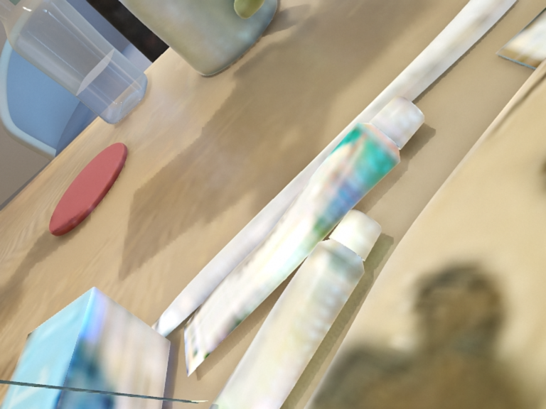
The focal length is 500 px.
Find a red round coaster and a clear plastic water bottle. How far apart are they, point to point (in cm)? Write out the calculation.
Red round coaster: pixel (77, 210), depth ~ 37.6 cm
Clear plastic water bottle: pixel (54, 26), depth ~ 40.5 cm
Gap across the image ~ 15.1 cm
Depth gap = 40.5 - 37.6 = 2.9 cm
Total distance = sqrt(gap across the image**2 + depth gap**2) = sqrt(15.1**2 + 2.9**2) = 15.4 cm
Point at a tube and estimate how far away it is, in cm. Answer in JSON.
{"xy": [261, 382], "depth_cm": 14.1}
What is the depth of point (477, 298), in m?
0.105
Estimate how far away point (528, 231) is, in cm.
10.3
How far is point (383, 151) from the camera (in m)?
0.161
